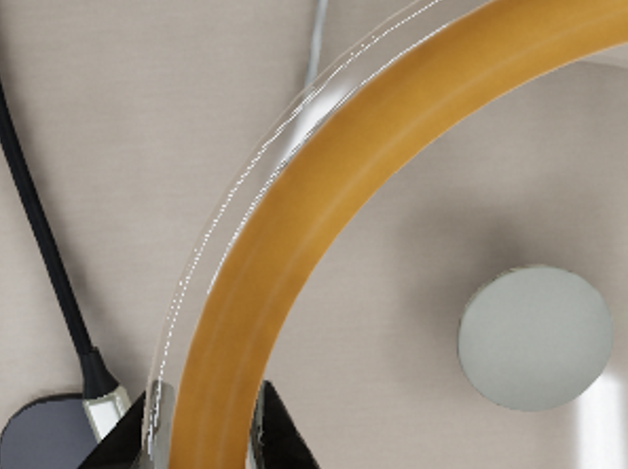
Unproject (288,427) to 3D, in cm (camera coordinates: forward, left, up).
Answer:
(8.9, 0.4, -3.0)

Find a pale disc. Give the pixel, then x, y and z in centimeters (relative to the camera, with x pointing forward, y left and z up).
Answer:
(546, 360), at (14.3, -5.5, -3.0)

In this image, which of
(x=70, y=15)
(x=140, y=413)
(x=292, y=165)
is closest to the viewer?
(x=292, y=165)

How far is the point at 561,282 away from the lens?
13.9 cm

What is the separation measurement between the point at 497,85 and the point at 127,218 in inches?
4.36

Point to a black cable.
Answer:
(98, 400)

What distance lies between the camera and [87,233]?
0.153 m

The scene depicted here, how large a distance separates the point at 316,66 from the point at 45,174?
3.07 inches

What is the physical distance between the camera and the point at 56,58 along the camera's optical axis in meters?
0.143

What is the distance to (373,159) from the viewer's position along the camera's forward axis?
0.070m

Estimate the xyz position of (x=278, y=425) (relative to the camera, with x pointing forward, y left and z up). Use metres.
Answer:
(0.089, 0.006, -0.030)

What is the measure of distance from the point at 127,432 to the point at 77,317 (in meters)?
0.071

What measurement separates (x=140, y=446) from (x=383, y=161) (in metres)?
0.056

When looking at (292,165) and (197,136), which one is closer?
(292,165)

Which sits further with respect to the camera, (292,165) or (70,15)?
(70,15)

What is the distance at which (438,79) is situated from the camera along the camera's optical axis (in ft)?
0.225

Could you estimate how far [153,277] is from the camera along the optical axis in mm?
156

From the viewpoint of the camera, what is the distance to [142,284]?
15.6cm

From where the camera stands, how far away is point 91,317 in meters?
0.158

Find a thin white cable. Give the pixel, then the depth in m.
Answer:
(320, 32), 0.143 m
